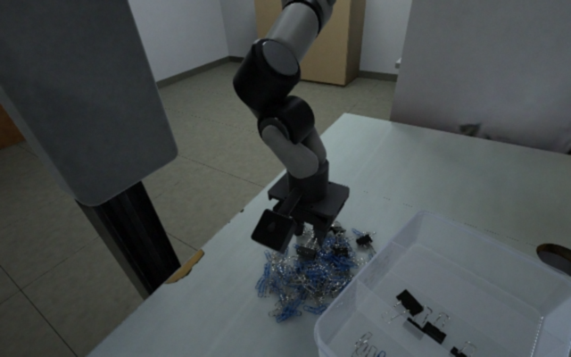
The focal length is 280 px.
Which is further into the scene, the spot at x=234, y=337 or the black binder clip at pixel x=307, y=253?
black binder clip at pixel x=307, y=253
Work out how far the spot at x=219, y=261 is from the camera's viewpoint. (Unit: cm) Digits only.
48.0
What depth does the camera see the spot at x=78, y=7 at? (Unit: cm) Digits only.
31.0
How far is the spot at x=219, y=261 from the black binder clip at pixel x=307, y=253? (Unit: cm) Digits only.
15.3
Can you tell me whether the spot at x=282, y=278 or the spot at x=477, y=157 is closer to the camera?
spot at x=282, y=278
